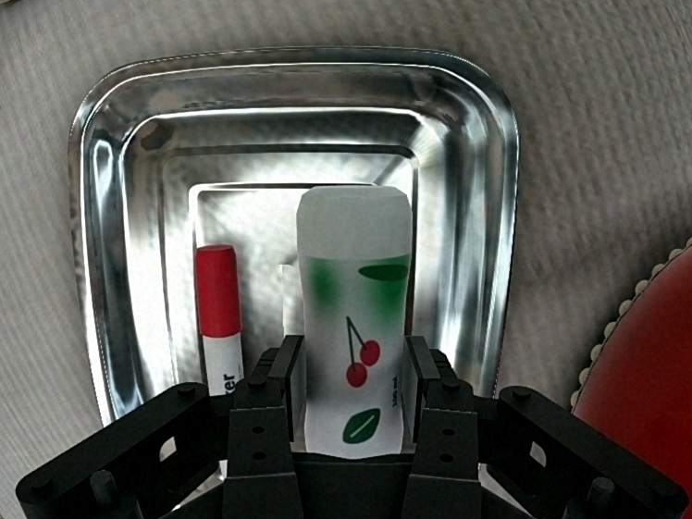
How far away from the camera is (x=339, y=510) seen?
2.72 inches

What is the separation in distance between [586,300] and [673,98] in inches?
4.42

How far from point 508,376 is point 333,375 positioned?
4.19 inches

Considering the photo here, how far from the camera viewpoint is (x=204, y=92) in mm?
170

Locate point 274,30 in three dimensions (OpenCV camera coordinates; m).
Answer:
(-0.030, -0.098, 0.173)

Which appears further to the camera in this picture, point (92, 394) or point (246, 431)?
point (92, 394)

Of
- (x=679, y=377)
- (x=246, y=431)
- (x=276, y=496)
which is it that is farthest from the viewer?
(x=679, y=377)

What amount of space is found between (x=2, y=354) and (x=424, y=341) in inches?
9.25

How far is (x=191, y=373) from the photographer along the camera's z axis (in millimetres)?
200

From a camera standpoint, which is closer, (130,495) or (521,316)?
(130,495)

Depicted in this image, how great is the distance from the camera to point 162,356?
7.88 inches

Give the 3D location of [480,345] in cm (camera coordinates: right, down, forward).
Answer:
(5.7, 3.6, 18.1)

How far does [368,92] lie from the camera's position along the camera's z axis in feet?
0.557

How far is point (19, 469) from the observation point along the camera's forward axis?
221mm

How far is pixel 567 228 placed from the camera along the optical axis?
18.5 cm

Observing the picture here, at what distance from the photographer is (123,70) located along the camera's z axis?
0.521 ft

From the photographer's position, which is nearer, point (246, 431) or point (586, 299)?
point (246, 431)

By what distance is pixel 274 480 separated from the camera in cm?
6.5

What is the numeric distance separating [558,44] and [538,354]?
14.4cm

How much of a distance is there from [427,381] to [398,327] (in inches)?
0.86

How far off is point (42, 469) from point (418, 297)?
15.6 centimetres

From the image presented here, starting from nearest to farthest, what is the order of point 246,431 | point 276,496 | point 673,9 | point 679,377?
point 276,496
point 246,431
point 679,377
point 673,9

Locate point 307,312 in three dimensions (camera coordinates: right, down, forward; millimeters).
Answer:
(-12, 16, 138)
